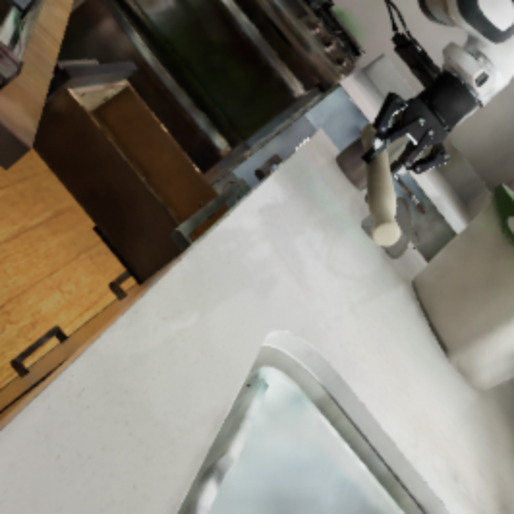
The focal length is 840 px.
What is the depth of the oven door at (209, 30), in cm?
266.8
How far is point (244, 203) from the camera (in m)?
0.914
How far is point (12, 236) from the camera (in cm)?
223.4
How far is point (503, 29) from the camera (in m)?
1.189
